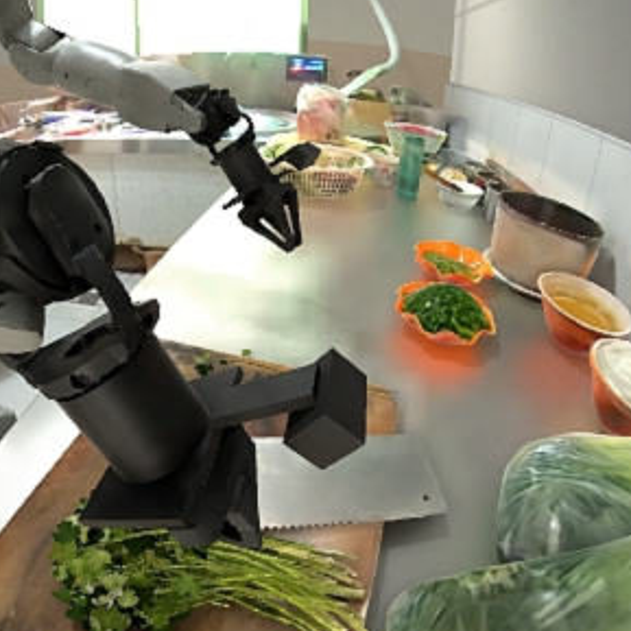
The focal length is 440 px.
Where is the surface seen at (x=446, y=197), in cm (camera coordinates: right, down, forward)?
(37.2, -32.0, 114.9)

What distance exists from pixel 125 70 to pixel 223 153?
0.20 m

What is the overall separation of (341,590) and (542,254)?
656 mm

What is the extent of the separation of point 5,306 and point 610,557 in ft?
1.19

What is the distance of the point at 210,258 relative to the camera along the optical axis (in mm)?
775

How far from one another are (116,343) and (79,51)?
0.65m

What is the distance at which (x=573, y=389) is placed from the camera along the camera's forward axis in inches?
22.42

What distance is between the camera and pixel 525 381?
0.58 metres

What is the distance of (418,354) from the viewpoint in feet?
1.97

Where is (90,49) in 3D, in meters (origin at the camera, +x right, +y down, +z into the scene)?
(-0.336, -0.431, 0.534)

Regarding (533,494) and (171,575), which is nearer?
(171,575)

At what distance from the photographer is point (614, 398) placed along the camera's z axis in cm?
44.3

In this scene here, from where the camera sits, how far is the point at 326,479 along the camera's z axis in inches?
14.87

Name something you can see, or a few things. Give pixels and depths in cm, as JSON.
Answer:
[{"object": "cilantro sprig", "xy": [68, 531], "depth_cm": 21.8}, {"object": "large pot", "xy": [544, 232], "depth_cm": 69.3}, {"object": "small orange bowl", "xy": [457, 280], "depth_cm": 75.7}]

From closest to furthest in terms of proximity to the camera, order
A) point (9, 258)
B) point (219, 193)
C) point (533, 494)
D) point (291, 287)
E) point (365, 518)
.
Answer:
point (9, 258)
point (533, 494)
point (365, 518)
point (291, 287)
point (219, 193)

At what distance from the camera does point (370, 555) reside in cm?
32.1

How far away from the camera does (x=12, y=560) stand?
0.25 meters

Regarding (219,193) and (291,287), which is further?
(219,193)
